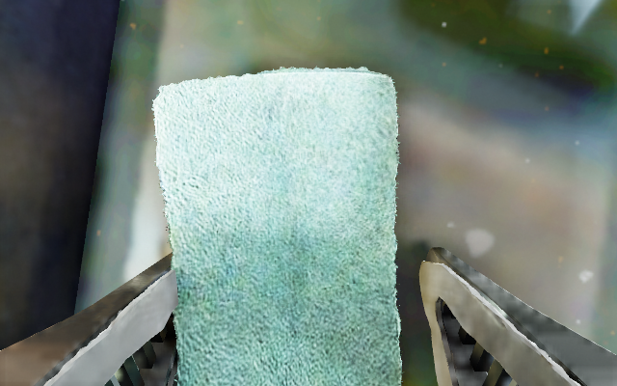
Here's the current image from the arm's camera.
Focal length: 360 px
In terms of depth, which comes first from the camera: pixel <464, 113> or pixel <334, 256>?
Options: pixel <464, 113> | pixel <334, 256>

pixel <334, 256>

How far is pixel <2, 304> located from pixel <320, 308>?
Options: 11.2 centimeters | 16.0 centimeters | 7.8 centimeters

7.8 centimeters

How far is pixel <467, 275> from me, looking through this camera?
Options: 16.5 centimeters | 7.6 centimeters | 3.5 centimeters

7.6 centimeters

